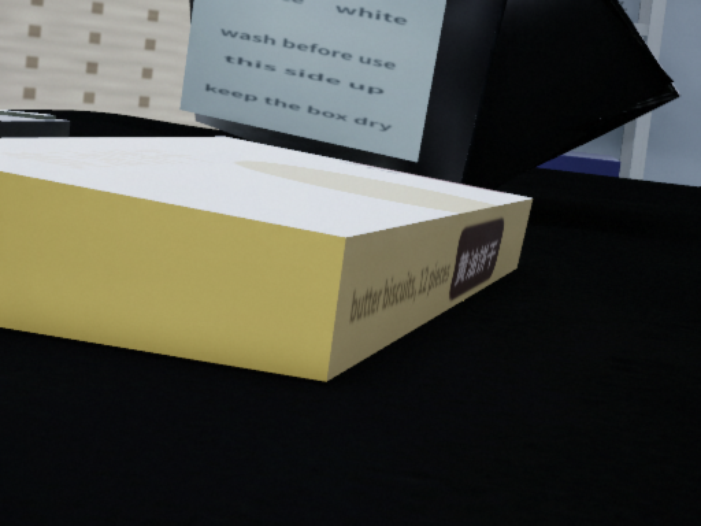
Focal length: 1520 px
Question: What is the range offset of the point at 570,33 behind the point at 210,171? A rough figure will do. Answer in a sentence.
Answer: How much farther the point at 570,33 is than the point at 210,171 from the camera: 20 cm.

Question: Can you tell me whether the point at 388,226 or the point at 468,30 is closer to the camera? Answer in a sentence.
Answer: Between the point at 468,30 and the point at 388,226, the nearer to the camera turns out to be the point at 388,226.

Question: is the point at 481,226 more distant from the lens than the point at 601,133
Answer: nope

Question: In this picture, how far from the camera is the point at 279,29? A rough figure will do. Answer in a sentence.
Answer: The picture puts the point at 279,29 at a depth of 46 cm.

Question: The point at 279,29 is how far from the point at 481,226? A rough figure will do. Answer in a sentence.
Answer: The segment joining the point at 481,226 and the point at 279,29 has a length of 20 cm.

